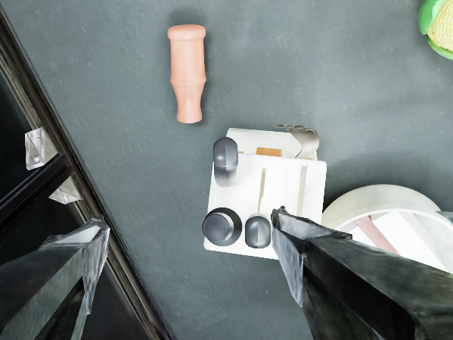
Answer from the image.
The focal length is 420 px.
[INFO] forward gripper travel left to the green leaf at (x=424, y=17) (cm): 15.9
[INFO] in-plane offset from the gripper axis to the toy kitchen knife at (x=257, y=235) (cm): right 3.6 / down 4.4
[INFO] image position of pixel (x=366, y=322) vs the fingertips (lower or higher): lower
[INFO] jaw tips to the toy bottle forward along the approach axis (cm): 20.7
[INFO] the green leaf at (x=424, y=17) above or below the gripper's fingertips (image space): above
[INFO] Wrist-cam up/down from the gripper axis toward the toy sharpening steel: down
